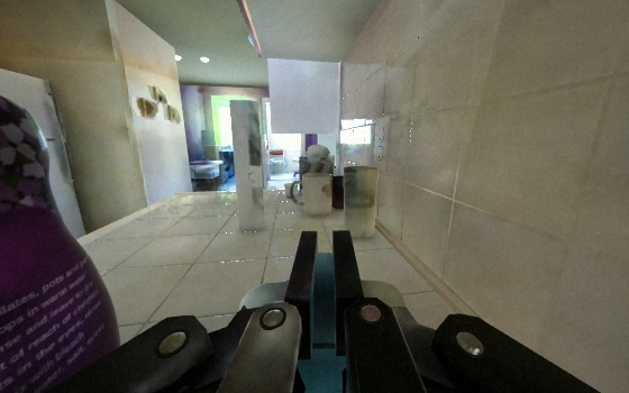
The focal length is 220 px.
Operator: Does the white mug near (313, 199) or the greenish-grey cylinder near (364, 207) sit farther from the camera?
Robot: That would be the white mug.
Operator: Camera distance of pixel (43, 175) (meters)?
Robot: Roughly 0.113 m.
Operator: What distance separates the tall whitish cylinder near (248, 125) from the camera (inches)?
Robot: Somewhere near 16.5 in.
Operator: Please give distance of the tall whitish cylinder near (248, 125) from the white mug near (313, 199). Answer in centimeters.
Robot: approx 23.1 cm
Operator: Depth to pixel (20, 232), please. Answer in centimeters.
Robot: Depth: 10.4 cm.
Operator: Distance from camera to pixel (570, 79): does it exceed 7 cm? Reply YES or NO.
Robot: YES
